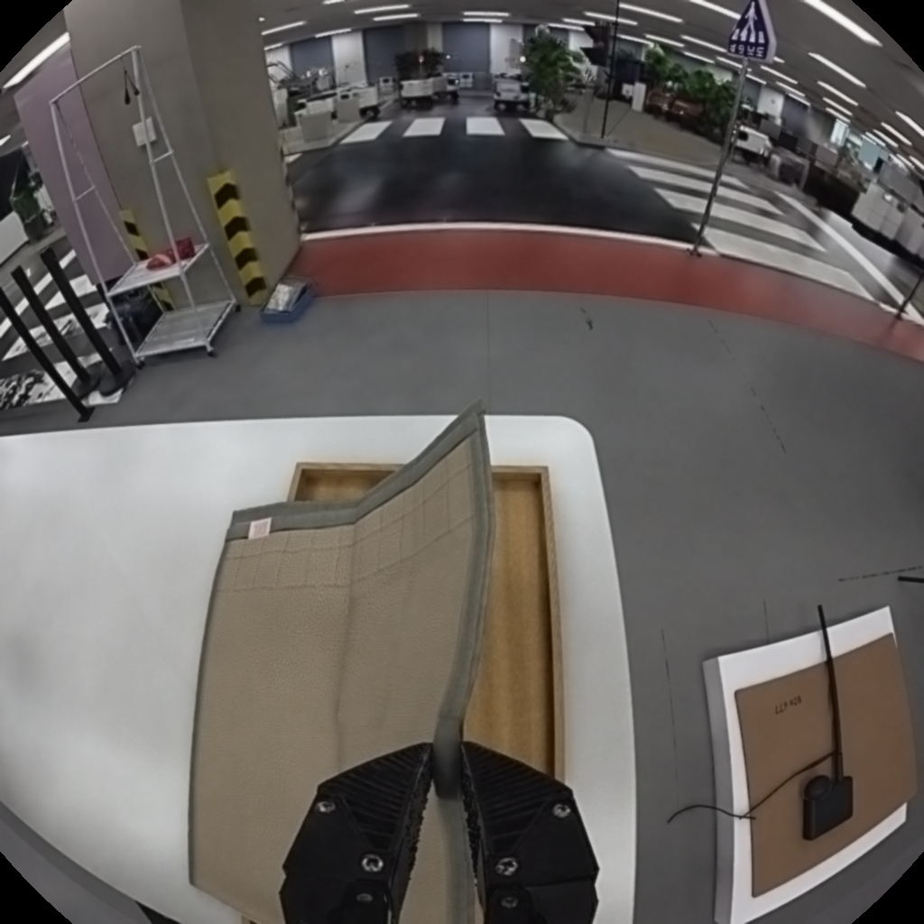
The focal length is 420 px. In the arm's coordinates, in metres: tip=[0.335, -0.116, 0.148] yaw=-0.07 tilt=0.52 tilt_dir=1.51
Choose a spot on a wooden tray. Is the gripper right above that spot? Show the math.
Wooden tray: at (558, 689)
Spot straight below the gripper: (457, 730)
Gap right in the picture: about 0.080 m
Gap up in the picture: about 0.030 m
Picture right, in the arm's axes = (cos(yaw), sin(yaw)) = (cos(-0.07), sin(-0.07)) = (0.998, -0.070)
Picture up, in the arm's axes = (-sin(yaw), cos(yaw)) = (0.070, 0.998)
Move = gap right * picture right + gap up * picture up = 0.080 * (0.998, -0.070) + 0.030 * (0.070, 0.998) = (0.082, 0.024) m
Target = tip + move = (0.335, -0.116) + (0.082, 0.024) = (0.417, -0.092) m
Length of the move = sqrt(0.082^2 + 0.024^2) = 0.085 m
Lined up (within 0.02 m)? 0.085 >= 0.02, so no
